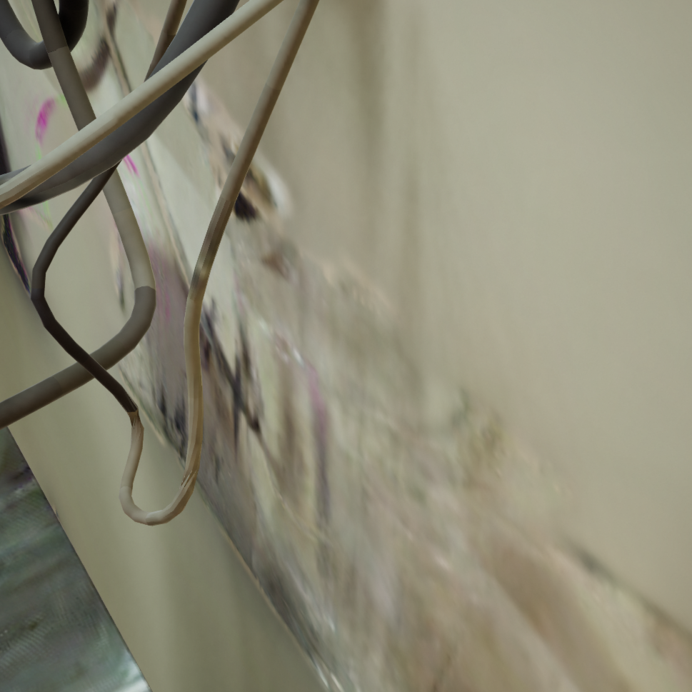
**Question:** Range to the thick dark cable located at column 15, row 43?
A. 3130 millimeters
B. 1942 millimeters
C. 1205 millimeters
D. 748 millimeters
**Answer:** D

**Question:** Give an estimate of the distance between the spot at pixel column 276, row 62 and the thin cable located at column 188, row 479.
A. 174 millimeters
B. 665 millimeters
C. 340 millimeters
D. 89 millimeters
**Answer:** A

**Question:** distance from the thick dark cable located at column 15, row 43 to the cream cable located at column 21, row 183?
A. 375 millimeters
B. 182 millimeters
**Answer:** A

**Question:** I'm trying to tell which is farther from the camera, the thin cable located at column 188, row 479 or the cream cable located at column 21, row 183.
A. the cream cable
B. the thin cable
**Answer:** B

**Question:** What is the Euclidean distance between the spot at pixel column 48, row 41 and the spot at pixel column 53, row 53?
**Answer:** 7 millimeters

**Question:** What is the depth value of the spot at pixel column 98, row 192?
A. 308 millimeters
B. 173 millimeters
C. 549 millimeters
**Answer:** C

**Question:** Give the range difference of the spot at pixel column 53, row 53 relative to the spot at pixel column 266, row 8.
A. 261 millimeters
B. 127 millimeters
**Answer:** A

